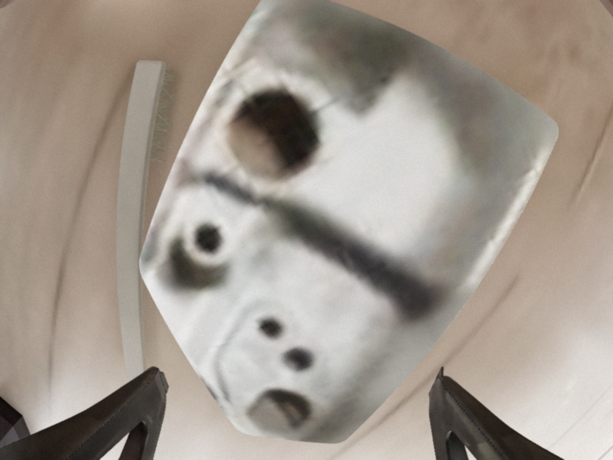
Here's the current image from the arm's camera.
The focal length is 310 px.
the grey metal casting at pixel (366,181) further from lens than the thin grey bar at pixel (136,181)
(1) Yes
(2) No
(2) No
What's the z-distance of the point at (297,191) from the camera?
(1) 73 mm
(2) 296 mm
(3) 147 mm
(1) 73 mm
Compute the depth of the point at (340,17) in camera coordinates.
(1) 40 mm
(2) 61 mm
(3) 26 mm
(2) 61 mm
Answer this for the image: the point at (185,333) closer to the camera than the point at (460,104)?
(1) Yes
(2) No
(2) No
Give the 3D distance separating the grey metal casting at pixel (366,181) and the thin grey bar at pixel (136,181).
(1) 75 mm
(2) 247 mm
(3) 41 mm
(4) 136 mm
(1) 75 mm
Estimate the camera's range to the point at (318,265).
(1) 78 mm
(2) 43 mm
(1) 78 mm
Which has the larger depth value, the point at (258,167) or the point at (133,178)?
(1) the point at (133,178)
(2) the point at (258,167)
(1) the point at (133,178)
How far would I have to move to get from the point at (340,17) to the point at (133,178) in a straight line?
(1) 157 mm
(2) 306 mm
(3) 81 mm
(3) 81 mm
